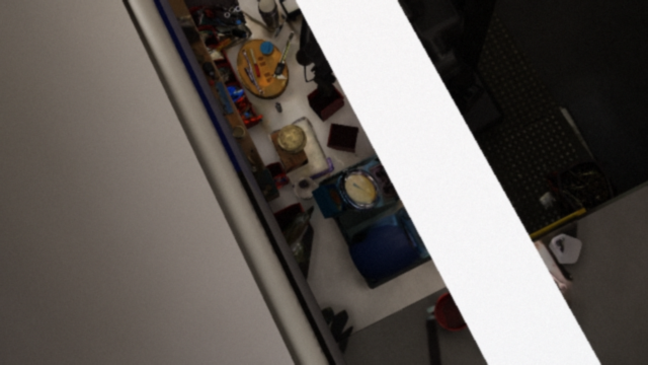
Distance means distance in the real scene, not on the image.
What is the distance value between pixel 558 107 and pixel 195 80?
2.448 metres

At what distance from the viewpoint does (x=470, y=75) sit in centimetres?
350.3

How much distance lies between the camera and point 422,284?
3.761m

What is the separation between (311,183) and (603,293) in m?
1.346

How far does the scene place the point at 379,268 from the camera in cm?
346.9

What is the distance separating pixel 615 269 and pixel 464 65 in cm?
112.0

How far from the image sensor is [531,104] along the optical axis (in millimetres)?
4801

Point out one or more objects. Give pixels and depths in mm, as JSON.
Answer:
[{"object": "round golden tray", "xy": [266, 71], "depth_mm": 3975}]

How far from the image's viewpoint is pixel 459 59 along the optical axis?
131.54 inches

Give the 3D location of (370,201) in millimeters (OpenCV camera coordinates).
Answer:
(194, 79, 3641)

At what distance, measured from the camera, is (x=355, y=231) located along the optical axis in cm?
370.8

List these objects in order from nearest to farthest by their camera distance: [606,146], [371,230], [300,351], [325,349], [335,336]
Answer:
1. [300,351]
2. [325,349]
3. [371,230]
4. [335,336]
5. [606,146]

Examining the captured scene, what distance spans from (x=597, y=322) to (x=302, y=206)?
1.365 metres

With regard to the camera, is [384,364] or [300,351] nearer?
[300,351]

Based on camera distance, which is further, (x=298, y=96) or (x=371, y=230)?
(x=298, y=96)

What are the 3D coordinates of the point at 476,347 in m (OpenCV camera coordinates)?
(0.649, 0.701, 3.688)

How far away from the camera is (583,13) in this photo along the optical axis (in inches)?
193.15

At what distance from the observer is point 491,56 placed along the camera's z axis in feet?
16.002
